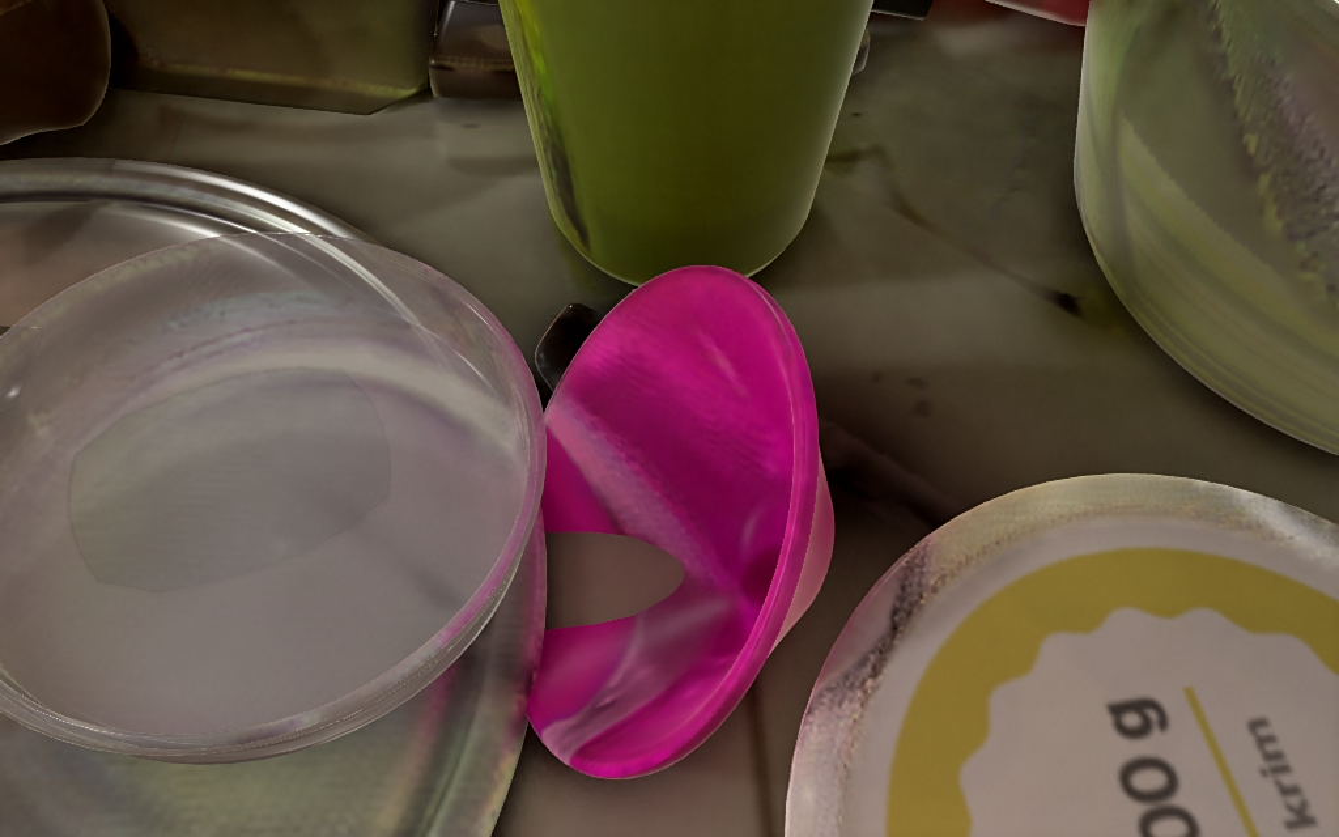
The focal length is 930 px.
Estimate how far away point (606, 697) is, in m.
0.170
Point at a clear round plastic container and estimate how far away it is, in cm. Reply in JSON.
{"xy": [174, 475], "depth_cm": 18.4}
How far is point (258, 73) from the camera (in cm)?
26.5
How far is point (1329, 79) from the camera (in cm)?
14.2
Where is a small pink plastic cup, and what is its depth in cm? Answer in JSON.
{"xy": [744, 492], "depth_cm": 19.3}
